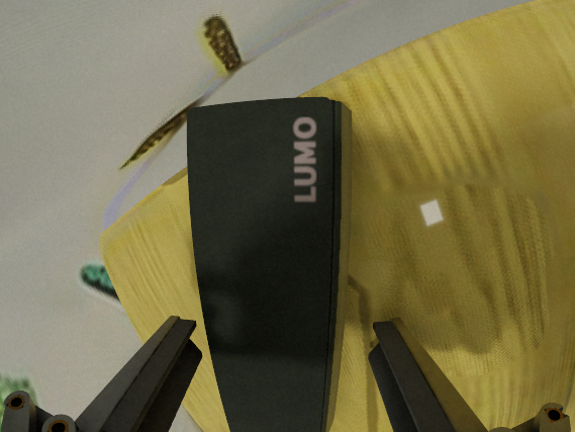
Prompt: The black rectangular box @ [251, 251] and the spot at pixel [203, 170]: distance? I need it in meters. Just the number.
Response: 0.031

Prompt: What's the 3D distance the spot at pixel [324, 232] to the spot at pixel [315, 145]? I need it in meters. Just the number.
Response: 0.026

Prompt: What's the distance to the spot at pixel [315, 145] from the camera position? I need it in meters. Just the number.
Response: 0.079

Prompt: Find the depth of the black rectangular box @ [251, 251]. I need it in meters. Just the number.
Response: 0.089

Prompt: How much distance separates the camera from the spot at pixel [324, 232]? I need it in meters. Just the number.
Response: 0.084

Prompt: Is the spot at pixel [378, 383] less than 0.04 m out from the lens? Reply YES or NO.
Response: NO.

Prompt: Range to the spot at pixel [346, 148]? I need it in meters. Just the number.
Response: 0.086

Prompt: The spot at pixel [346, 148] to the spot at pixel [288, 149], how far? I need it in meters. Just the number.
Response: 0.020

